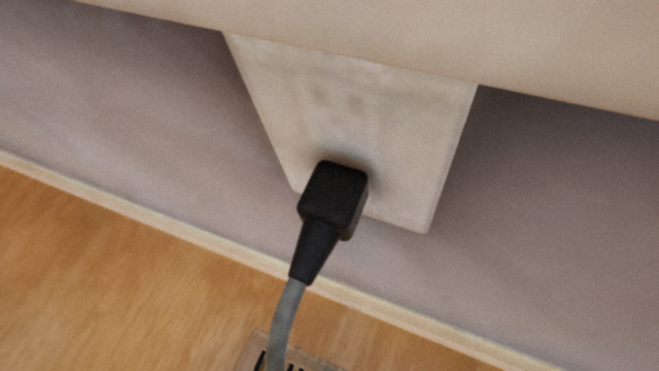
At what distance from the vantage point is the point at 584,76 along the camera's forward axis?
0.067 m

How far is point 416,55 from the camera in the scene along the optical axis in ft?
0.254

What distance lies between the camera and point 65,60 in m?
0.192

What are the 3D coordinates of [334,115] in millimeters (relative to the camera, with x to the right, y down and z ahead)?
(2, -25, 128)

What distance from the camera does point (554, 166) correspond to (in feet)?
0.379

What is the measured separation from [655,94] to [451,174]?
0.079 meters

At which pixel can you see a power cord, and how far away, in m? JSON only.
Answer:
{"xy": [272, 358], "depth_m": 0.137}

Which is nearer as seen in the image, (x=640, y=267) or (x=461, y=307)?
(x=640, y=267)

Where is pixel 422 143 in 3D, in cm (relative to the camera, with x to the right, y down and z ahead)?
(3.1, -1.4, 12.2)

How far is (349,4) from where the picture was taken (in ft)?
0.240

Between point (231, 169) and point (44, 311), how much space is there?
1.602 ft

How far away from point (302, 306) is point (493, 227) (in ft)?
1.203

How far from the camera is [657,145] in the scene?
0.094m

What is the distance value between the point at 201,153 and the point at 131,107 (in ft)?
0.153

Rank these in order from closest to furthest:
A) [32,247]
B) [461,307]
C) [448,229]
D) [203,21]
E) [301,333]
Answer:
1. [203,21]
2. [448,229]
3. [461,307]
4. [301,333]
5. [32,247]

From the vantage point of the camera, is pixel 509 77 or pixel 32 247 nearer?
pixel 509 77

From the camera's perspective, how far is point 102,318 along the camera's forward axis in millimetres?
508

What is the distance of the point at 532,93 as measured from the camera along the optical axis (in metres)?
0.074
